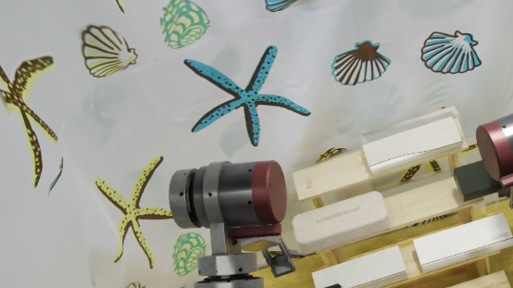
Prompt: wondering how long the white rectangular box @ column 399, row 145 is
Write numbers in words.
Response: One hundred fifty-nine millimetres.

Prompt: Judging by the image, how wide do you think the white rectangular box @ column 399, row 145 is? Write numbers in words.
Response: Fifty-eight millimetres.

